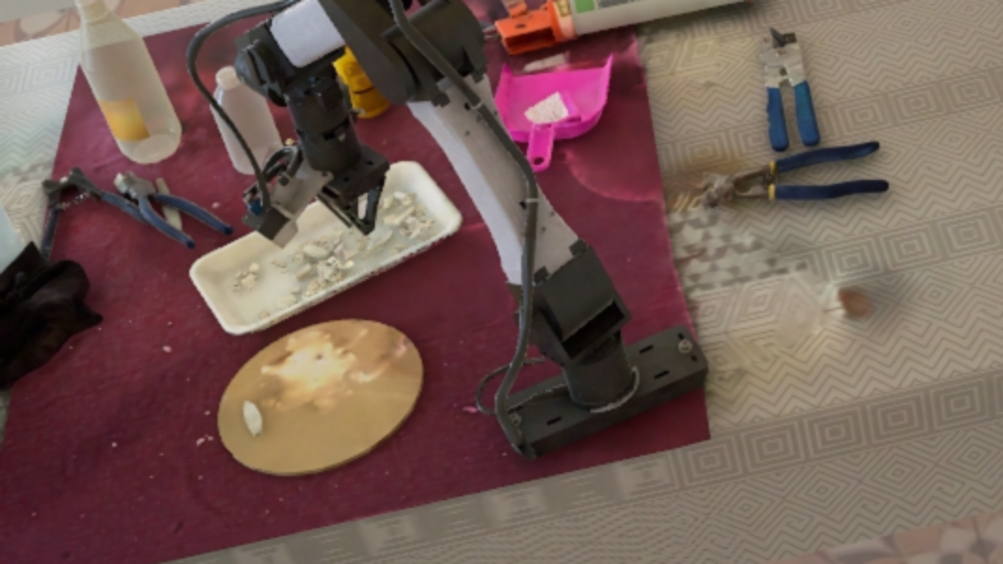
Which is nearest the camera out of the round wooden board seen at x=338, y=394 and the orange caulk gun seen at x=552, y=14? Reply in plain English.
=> It's the round wooden board.
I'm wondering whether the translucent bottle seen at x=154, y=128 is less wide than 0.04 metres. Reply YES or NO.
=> NO
